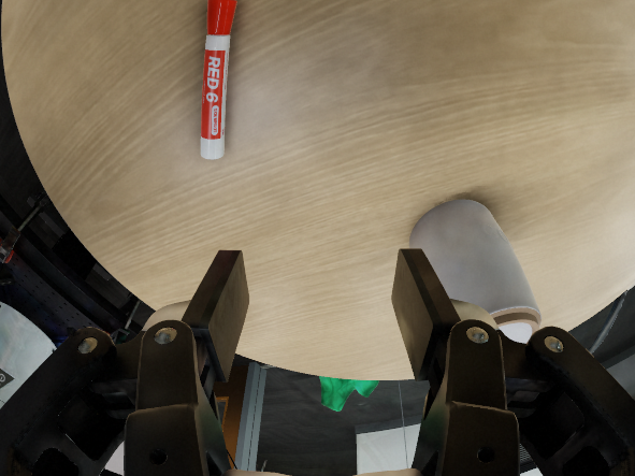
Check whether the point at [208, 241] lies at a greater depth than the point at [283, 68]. yes
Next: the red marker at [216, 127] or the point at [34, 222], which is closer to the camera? red marker at [216, 127]
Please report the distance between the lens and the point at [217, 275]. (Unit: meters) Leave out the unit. 0.084
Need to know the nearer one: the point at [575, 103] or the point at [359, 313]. point at [575, 103]
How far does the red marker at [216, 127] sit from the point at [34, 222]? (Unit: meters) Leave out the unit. 1.813
